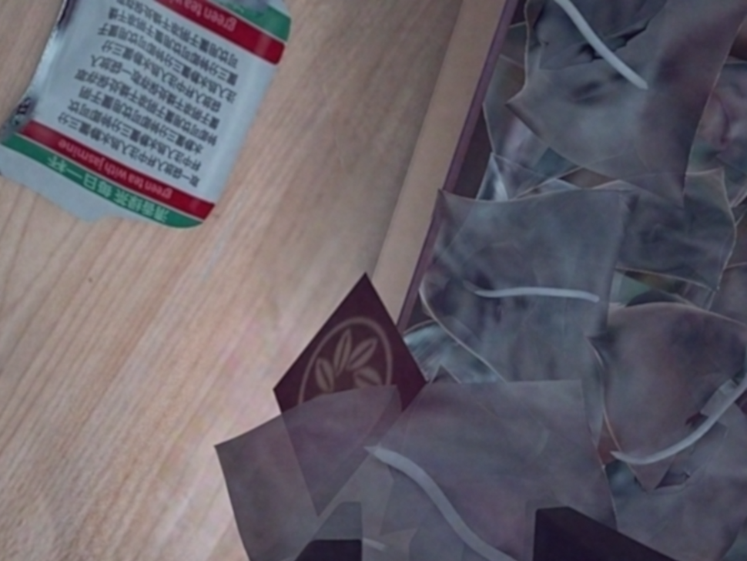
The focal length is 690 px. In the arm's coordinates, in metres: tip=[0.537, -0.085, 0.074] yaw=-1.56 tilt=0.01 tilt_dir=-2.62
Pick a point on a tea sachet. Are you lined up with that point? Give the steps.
Tea sachet: at (132, 152)
Where the gripper would land: (390, 296)
Error right in the picture ≈ -0.071 m
Error up in the picture ≈ 0.042 m
Picture right, in the arm's axes = (cos(yaw), sin(yaw)) = (cos(-1.56), sin(-1.56)) = (0.011, -1.000)
Picture up, in the arm's axes = (-sin(yaw), cos(yaw)) = (1.000, 0.011)
Move = error right × picture right + error up × picture up = -0.071 × (0.011, -1.000) + 0.042 × (1.000, 0.011) = (0.041, 0.071) m
New position = tip + move = (0.537, -0.085) + (0.041, 0.071) = (0.578, -0.014) m
Distance to move = √(0.041² + 0.071²) = 0.082 m
Lined up (within 0.02 m)? 0.082 ≥ 0.02, so no
